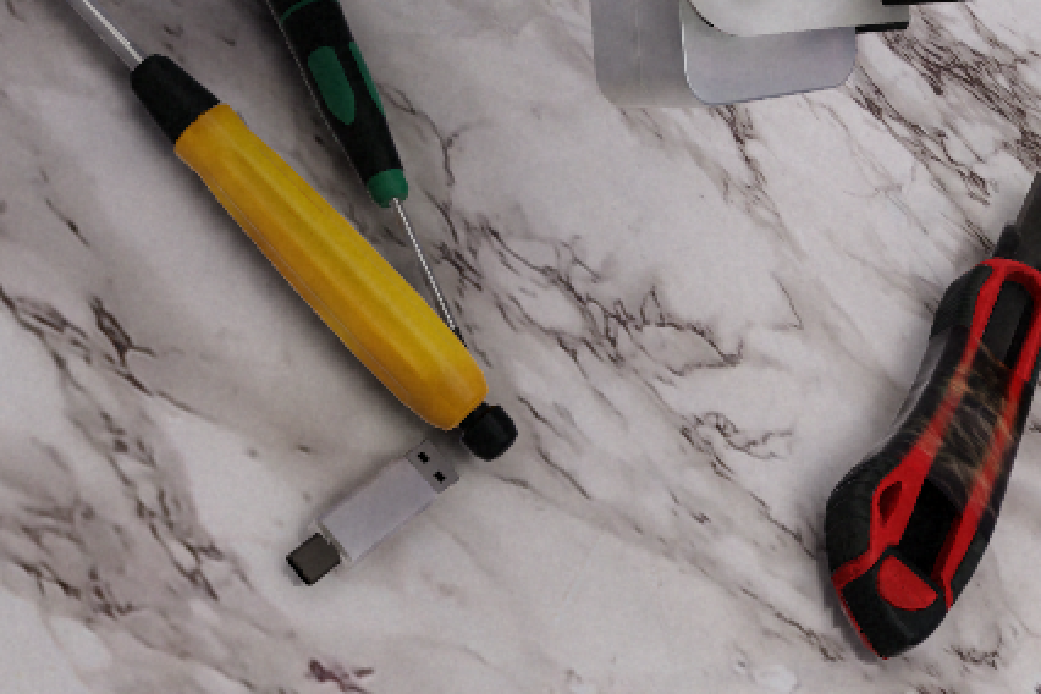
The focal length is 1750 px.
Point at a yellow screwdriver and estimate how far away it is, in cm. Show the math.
Location: (228, 167)
Edges: (224, 209), (280, 157)
Size in pixels = sqrt((280 - 224)**2 + (209 - 157)**2) = 76 px
Real size ~ 1.7 cm
Depth = focal length * real size / size in pixels = 1750 * 1.7 / 76 = 39.1 cm
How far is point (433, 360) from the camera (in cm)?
39.2
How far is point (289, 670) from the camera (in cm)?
36.0
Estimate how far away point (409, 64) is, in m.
0.460
